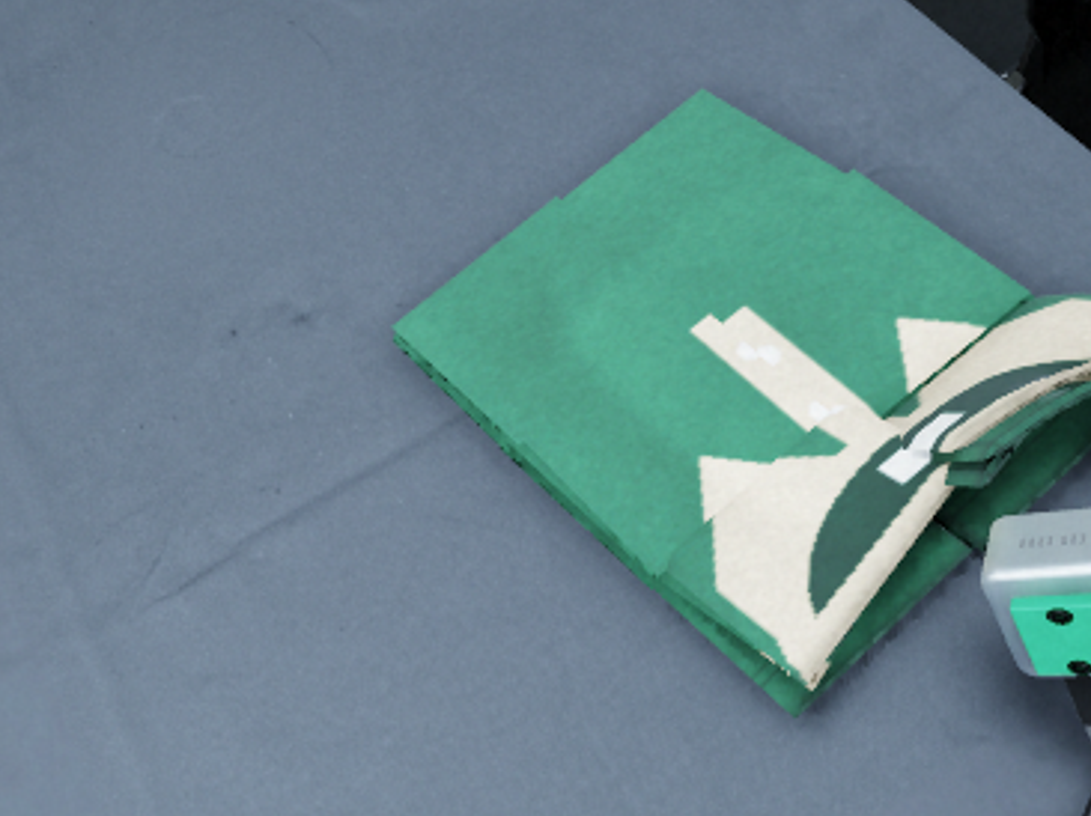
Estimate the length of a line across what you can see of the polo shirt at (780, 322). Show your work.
Physical size: about 21.4 cm
Edge pixels: (630, 146), (974, 550)
Size in pixels = sqrt((974 - 630)^2 + (550 - 146)^2) = 531 px
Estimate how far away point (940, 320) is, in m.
0.421
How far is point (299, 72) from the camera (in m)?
0.585
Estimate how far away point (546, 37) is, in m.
0.557
